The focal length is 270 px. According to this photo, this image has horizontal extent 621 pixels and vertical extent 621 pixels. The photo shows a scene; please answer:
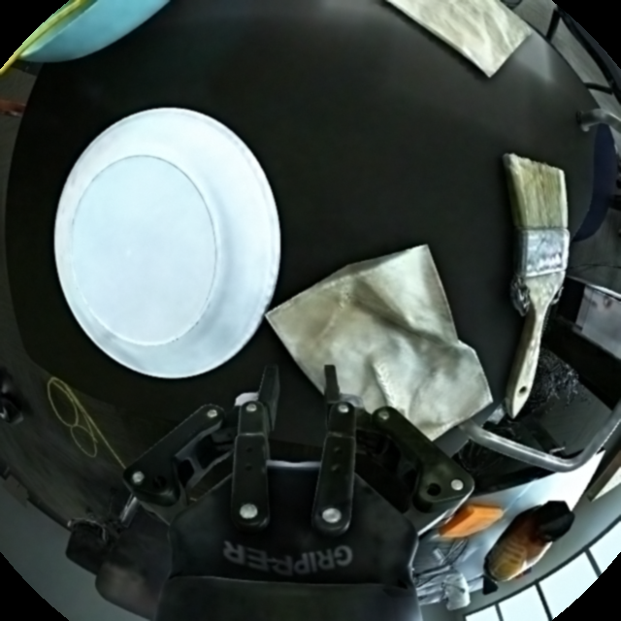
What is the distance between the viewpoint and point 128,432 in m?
1.151

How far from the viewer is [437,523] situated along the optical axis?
0.075 metres

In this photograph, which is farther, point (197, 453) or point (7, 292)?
point (7, 292)

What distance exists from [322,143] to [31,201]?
25.4 cm

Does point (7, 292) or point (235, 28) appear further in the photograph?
point (7, 292)

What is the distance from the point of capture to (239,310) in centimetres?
15.7

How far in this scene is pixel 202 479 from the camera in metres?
1.253

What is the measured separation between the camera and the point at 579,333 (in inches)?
27.69

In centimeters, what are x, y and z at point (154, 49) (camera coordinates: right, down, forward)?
(-10.7, -18.0, 10.1)

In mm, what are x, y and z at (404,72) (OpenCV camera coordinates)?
(57, -144, 112)

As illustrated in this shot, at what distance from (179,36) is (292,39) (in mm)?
81

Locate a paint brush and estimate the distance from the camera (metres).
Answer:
(540, 182), 0.122 metres

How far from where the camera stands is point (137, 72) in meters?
0.107

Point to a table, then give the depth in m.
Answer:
(544, 458), 0.134 m

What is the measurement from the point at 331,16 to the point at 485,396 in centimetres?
29.4

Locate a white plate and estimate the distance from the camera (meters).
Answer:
(147, 263), 0.143 meters

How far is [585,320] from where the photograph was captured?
66.8cm

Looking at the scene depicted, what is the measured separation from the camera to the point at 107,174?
0.403 feet

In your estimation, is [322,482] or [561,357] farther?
[561,357]

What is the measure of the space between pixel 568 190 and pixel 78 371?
455 mm
